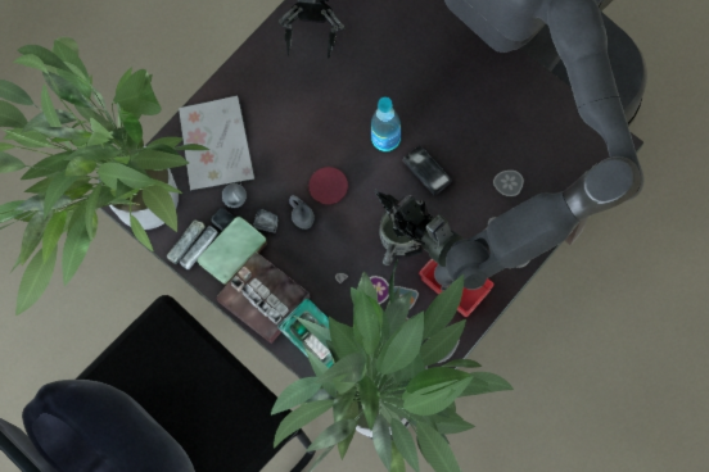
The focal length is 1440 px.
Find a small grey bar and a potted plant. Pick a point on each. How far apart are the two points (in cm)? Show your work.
Small grey bar: at (188, 261), depth: about 325.9 cm
Potted plant: at (145, 190), depth: about 303.8 cm
Difference across the image: about 17.3 cm
Depth difference = 325.9 - 303.8 = 22.1 cm
Distance = sqrt(difference across the image^2 + depth difference^2) = sqrt(17.3^2 + 22.1^2) = 28.1 cm
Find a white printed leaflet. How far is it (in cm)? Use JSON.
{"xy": [225, 159], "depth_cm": 335.7}
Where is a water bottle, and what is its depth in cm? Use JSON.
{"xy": [382, 126], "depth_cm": 323.4}
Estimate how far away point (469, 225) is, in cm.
331.3
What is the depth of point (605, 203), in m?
2.847
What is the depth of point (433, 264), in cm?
327.1
